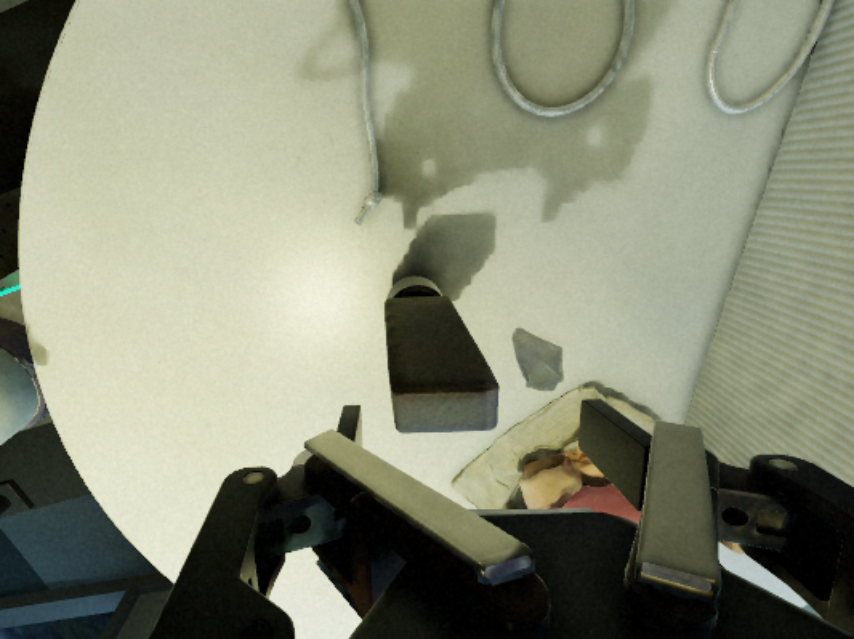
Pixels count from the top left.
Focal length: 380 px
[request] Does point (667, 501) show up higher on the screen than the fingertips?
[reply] No.
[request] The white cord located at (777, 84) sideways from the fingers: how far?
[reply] Roughly 22.6 centimeters right.
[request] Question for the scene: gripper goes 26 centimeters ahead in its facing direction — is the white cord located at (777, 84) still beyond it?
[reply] no
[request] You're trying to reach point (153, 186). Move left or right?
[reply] Point (153, 186)? left.
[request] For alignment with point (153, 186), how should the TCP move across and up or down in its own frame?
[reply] Move 20.3 centimeters left and 11.1 centimeters up.
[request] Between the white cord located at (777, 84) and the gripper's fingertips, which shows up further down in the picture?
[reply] The gripper's fingertips are further down in the picture.
